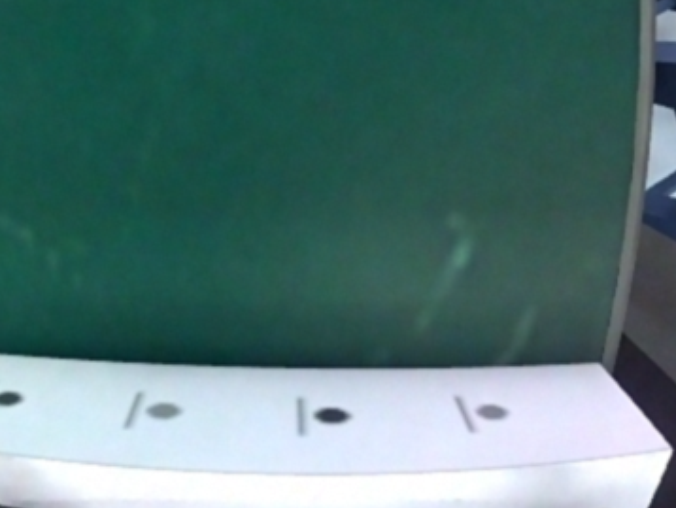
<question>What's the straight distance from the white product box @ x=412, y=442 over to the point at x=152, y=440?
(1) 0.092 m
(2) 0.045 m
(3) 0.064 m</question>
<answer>(2)</answer>
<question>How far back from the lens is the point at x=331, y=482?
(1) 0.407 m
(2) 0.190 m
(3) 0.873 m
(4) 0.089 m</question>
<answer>(4)</answer>
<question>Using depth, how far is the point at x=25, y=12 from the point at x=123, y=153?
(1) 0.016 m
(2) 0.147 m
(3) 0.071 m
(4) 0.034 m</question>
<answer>(4)</answer>
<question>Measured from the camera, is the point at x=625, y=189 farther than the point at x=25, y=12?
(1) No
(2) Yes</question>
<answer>(2)</answer>
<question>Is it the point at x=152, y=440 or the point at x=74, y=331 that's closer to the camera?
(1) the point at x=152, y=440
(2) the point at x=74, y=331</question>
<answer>(1)</answer>
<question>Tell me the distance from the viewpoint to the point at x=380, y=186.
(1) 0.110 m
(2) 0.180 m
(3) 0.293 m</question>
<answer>(1)</answer>
